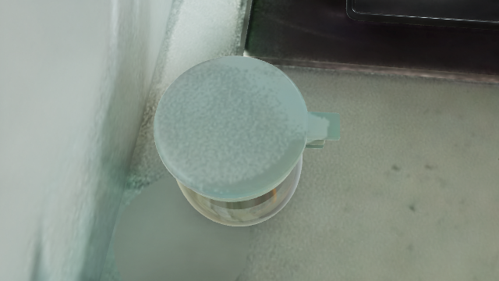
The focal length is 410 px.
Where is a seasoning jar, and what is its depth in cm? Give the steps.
Pixel: (232, 108)
Edges: (171, 83), (296, 185)
Size in the image = √((296 - 171)² + (185 - 83)²) = 161 px
True size ≈ 9.7 cm
Depth = focal length · true size / size in the image = 410 · 9.7 / 161 = 24.7 cm
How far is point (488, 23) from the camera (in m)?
0.337
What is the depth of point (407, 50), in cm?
33.7
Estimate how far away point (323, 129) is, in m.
0.222
